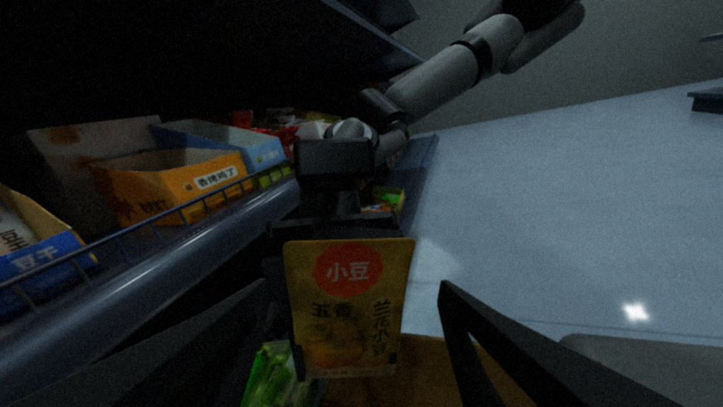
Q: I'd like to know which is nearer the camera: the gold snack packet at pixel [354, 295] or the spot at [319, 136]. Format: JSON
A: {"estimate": "gold snack packet at pixel [354, 295]"}
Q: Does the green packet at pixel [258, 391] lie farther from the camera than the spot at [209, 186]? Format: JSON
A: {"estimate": true}
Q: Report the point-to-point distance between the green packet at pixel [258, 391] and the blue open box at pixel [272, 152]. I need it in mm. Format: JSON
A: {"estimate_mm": 407}
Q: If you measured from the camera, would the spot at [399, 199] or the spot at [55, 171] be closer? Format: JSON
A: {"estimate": "spot at [55, 171]"}
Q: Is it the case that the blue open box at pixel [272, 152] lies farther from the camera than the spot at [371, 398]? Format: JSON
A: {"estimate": true}
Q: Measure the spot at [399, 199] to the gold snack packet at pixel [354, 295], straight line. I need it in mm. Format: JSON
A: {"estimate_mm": 974}
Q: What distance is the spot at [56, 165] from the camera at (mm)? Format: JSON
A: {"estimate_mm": 340}
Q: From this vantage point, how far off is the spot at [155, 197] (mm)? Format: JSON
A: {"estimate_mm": 311}
